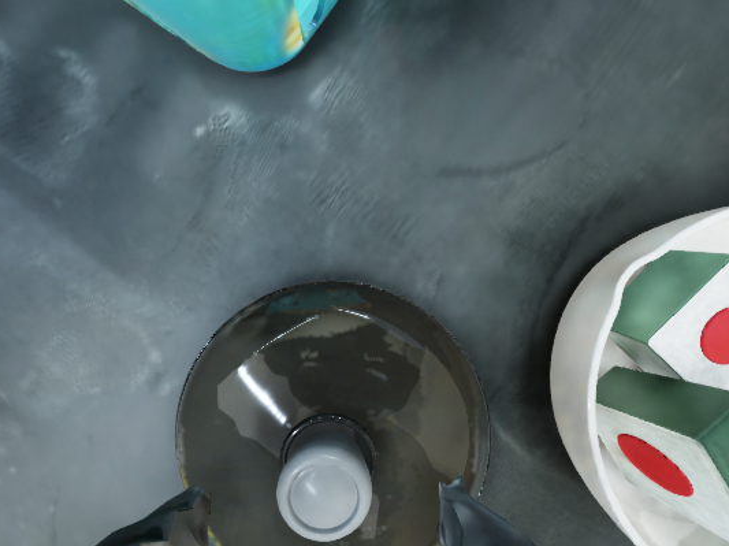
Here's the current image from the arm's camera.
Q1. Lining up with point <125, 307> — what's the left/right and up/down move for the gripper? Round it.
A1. Left 8 centimetres, then up 5 centimetres.

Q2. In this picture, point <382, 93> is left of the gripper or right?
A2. Right.

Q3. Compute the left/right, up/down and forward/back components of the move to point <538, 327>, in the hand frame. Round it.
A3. Right 8 centimetres, then up 4 centimetres, then forward 4 centimetres.

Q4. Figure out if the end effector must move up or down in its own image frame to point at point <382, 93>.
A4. Up.

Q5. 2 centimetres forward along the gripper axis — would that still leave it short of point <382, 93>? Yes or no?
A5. Yes.

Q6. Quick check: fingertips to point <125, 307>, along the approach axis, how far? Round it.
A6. 4 centimetres.

